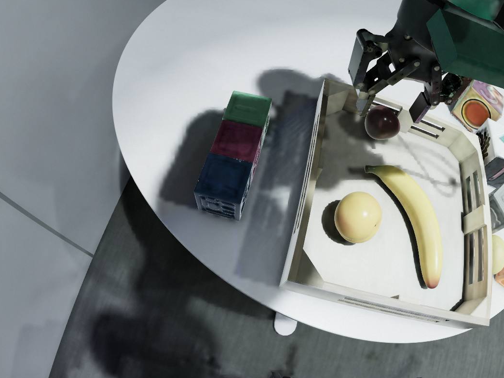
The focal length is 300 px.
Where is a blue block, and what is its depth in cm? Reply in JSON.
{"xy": [214, 182], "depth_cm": 32.7}
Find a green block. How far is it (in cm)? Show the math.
Pixel: (252, 104)
Endpoints: (224, 112), (268, 124)
Apparent size = √((268 - 224)² + (124 - 112)²) = 46 px
Physical size ≈ 6.0 cm
Distance = focal length × physical size / apparent size = 300 × 6.0 / 46 = 39.1 cm
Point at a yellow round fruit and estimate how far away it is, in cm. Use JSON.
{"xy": [354, 218], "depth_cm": 29.4}
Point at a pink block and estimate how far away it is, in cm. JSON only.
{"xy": [231, 132], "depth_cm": 35.2}
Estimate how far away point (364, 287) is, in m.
0.32
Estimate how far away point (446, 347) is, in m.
0.88
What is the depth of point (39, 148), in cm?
69.4
